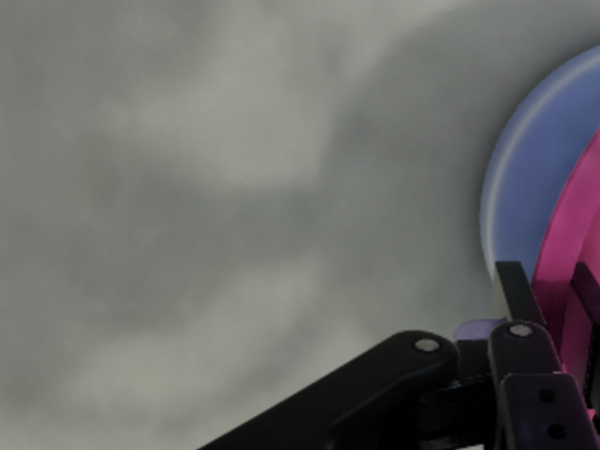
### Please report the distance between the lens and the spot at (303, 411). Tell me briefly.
Looking through the camera, the spot at (303, 411) is about 3.9 in away.

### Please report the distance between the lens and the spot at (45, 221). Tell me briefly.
Looking through the camera, the spot at (45, 221) is about 11.9 in away.

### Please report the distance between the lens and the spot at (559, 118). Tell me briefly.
Looking through the camera, the spot at (559, 118) is about 8.1 in away.

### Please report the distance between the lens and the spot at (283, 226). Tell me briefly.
Looking through the camera, the spot at (283, 226) is about 11.0 in away.

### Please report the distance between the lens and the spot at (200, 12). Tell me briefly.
Looking through the camera, the spot at (200, 12) is about 10.2 in away.

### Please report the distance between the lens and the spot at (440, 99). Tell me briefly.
Looking through the camera, the spot at (440, 99) is about 9.8 in away.

